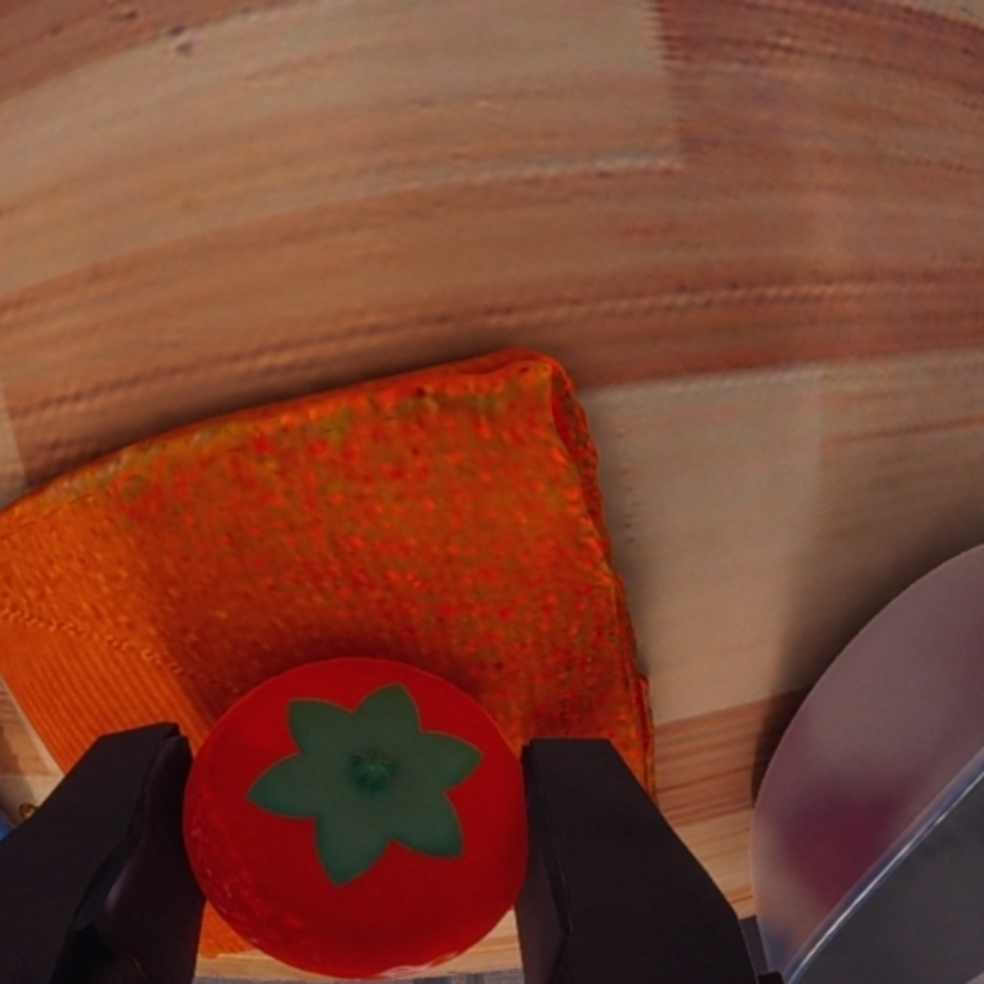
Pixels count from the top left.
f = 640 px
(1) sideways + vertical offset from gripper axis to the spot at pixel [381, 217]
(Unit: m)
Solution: right by 0.002 m, up by 0.073 m
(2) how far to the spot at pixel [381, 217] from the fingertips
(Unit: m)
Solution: 0.077 m
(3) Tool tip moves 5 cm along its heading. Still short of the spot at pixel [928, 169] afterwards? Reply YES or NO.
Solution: NO
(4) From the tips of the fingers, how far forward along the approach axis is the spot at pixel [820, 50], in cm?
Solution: 2.2 cm
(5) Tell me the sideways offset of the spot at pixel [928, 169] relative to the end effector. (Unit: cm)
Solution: right by 8.7 cm
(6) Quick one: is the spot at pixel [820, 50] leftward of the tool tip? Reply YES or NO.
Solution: NO
